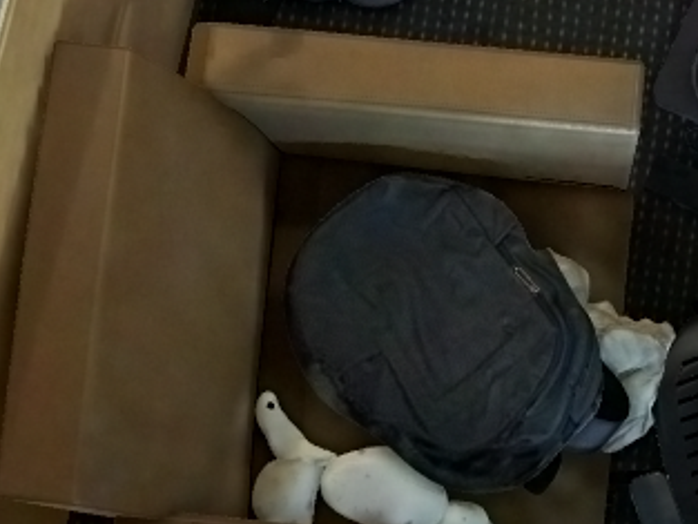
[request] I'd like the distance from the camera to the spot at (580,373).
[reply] 2.16 m
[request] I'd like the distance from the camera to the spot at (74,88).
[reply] 2.04 m
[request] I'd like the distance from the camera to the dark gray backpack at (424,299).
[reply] 2.21 m
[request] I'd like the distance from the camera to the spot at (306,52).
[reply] 2.19 m
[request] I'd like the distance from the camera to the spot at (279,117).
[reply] 2.24 m
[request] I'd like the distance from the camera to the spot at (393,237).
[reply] 2.24 m
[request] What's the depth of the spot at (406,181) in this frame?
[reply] 2.27 m
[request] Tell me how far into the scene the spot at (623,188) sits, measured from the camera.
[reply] 2.39 m
